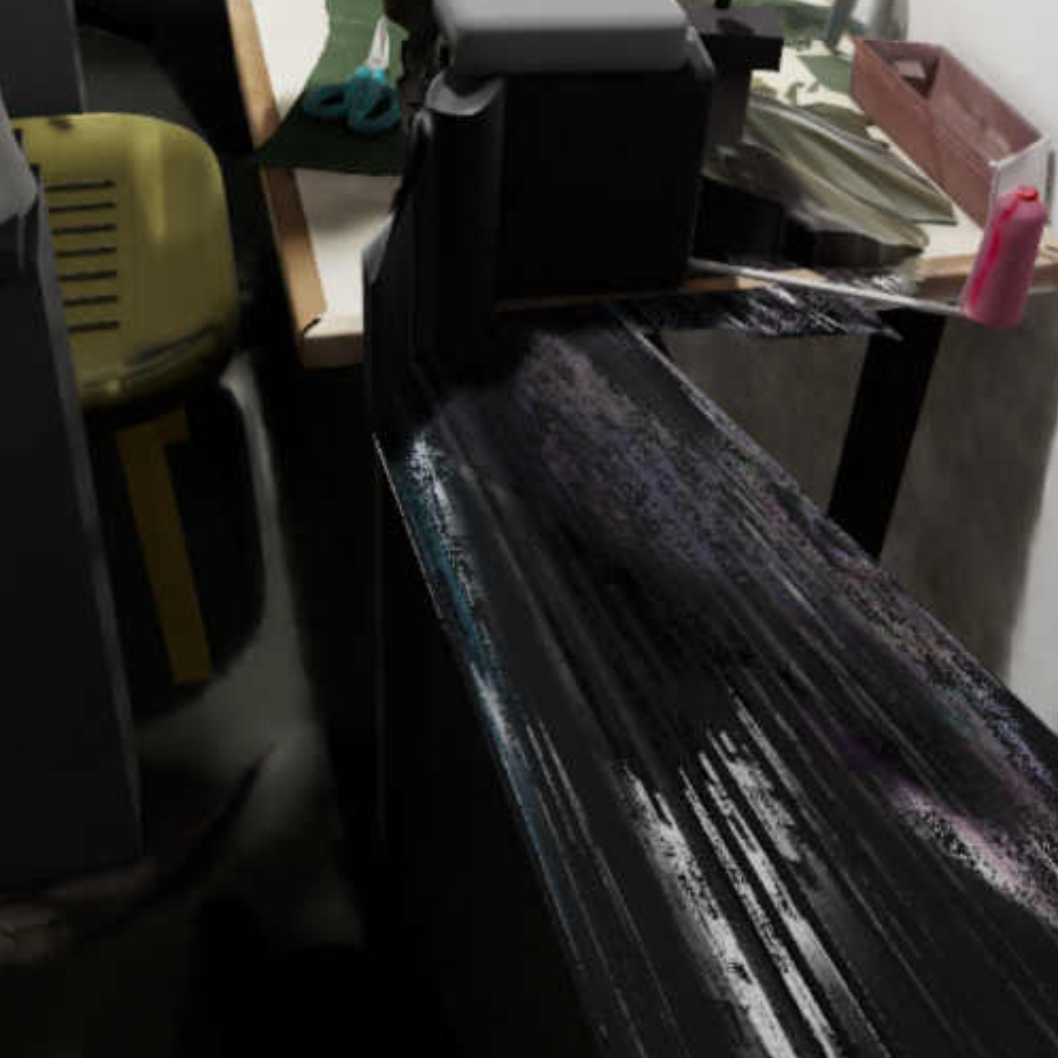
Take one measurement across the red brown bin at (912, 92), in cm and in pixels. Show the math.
True size ≈ 9.5 cm
Edges: (909, 159), (987, 80)
Size in the image = √((987 − 909)² + (159 − 80)²) = 111 px
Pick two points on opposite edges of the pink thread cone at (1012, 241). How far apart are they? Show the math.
True size ≈ 10.4 cm
Edges: (984, 326), (1031, 187)
Size in the image = √((1031 − 984)² + (326 − 187)²) = 147 px
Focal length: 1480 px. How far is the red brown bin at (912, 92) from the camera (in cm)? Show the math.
Depth = focal length × true size ÷ size in the image = 1480 × 9.5 ÷ 111 = 126.7 cm
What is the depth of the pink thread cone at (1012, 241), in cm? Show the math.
Depth = focal length × true size ÷ size in the image = 1480 × 10.4 ÷ 147 = 104.7 cm
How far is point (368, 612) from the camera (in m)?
1.81
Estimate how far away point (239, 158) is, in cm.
261.9
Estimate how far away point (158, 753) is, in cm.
162.7
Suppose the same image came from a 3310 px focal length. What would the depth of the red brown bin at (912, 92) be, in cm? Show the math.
Depth = focal length × true size ÷ size in the image = 3310 × 9.5 ÷ 111 = 283.3 cm
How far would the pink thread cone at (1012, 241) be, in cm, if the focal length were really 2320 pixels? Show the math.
Depth = focal length × true size ÷ size in the image = 2320 × 10.4 ÷ 147 = 164.1 cm
